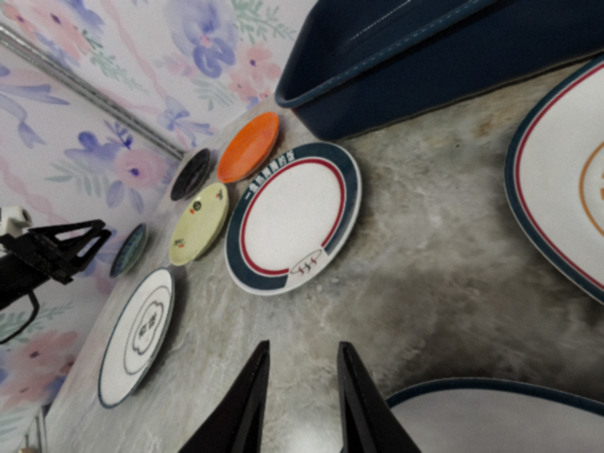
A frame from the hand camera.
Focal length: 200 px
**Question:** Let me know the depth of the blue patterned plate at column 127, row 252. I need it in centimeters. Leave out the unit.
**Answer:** 54.0

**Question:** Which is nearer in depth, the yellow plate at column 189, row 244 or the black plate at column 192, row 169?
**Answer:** yellow plate

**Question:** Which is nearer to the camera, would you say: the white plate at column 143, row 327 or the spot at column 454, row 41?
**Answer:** spot at column 454, row 41

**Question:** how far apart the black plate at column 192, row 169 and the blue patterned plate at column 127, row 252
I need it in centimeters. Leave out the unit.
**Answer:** 29.5

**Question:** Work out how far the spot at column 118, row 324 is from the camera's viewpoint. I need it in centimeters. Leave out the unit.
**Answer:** 33.2

